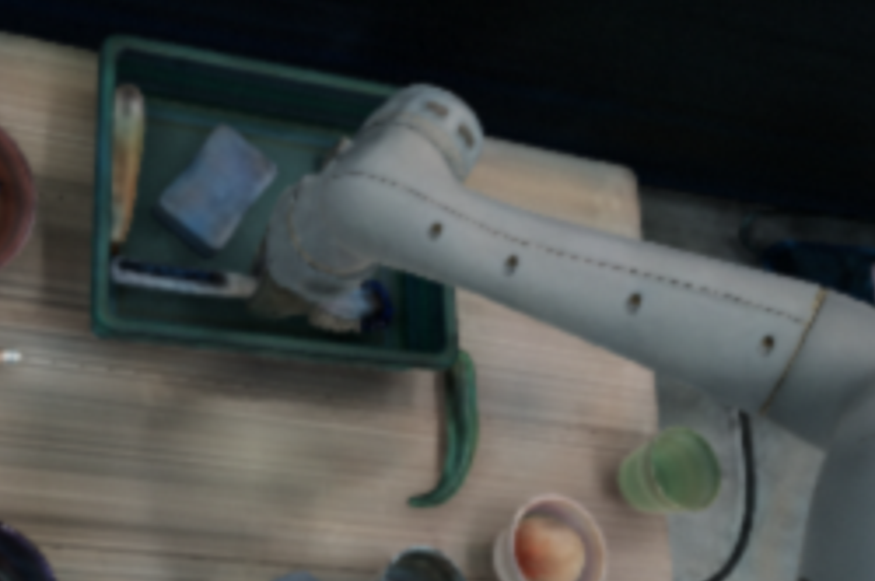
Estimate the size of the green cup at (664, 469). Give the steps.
Real span ≈ 9.2 cm
Opposite edges: (619, 469), (721, 469)
Span in pixels = 721 - 619 = 102 px
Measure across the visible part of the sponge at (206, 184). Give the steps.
Real span ≈ 6.7 cm
Opposite edges: (185, 167), (244, 215)
Span in pixels = √((244 - 185)² + (215 - 167)²) = 76 px
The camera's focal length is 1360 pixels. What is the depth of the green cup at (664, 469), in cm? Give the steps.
Distance = focal length × real span / span in pixels = 1360 × 9.2 / 102 = 122.7 cm
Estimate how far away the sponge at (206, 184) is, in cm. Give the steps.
Distance = focal length × real span / span in pixels = 1360 × 6.7 / 76 = 119.9 cm
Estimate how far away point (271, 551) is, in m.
1.137
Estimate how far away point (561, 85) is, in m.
1.742
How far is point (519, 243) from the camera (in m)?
0.869
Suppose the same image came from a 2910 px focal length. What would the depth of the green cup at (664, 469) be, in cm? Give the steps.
Distance = focal length × real span / span in pixels = 2910 × 9.2 / 102 = 262.5 cm
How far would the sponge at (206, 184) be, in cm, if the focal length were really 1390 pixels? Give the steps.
Distance = focal length × real span / span in pixels = 1390 × 6.7 / 76 = 122.5 cm
